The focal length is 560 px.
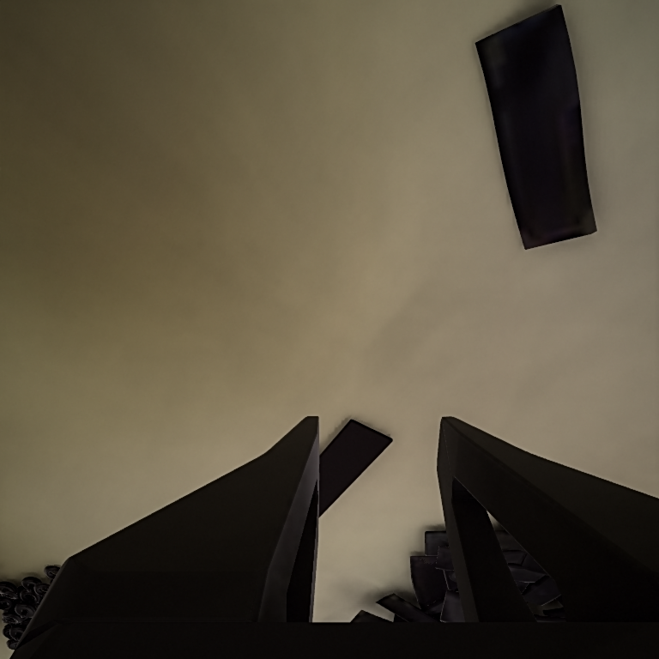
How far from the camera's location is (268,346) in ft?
0.501

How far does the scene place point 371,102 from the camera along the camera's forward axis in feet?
0.377

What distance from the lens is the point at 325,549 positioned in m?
0.204

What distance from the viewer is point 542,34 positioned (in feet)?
0.339

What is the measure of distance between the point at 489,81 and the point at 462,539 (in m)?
0.089

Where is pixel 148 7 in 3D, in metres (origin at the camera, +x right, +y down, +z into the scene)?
(-0.035, -0.062, 0.108)

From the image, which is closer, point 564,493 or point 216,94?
point 564,493

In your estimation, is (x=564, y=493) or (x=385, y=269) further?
(x=385, y=269)

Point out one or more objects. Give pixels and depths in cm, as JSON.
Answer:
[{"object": "black strip", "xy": [351, 444], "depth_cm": 16.9}]

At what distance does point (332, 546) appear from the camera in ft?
0.665

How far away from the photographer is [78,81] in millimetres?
116

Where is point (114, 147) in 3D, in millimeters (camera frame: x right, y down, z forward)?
(-48, -41, 124)

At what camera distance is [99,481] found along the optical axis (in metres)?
0.191

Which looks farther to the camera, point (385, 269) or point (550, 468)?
point (385, 269)

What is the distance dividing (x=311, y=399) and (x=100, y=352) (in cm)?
6.1

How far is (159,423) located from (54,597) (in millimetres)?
130

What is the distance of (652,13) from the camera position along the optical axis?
0.103 meters

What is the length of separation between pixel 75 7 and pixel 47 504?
6.46 inches
